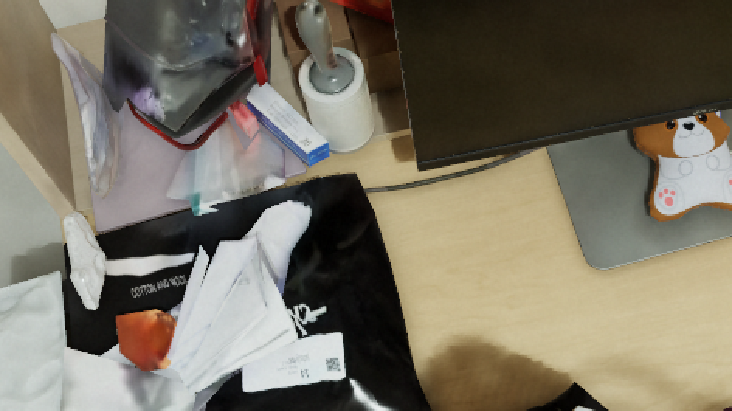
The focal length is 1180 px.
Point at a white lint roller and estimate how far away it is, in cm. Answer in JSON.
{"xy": [328, 100], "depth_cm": 115.3}
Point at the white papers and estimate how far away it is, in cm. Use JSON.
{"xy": [233, 312], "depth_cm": 109.1}
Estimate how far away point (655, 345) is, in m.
1.146
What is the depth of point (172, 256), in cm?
118.9
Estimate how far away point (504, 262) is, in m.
1.196
